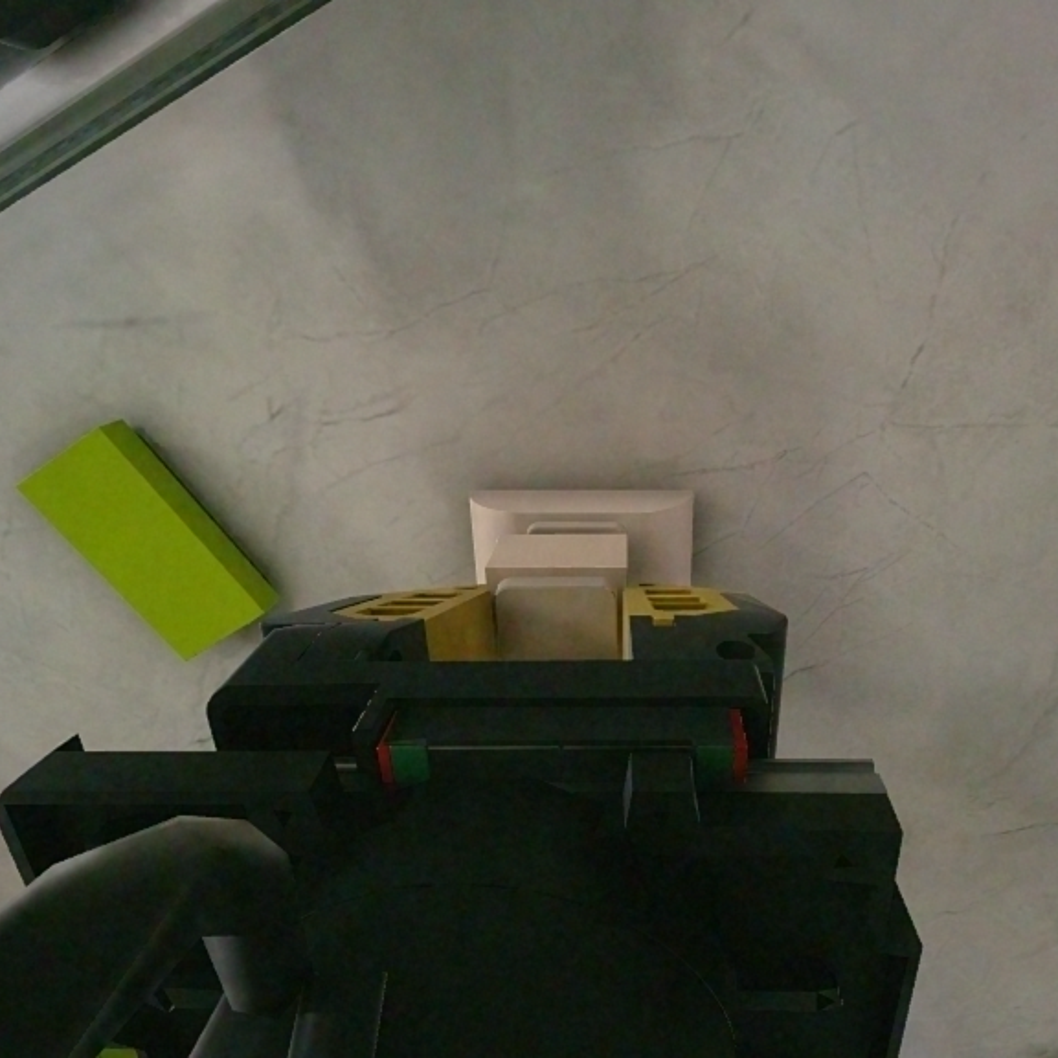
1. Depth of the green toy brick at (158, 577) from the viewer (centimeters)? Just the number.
19.9
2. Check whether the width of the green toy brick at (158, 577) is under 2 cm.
no
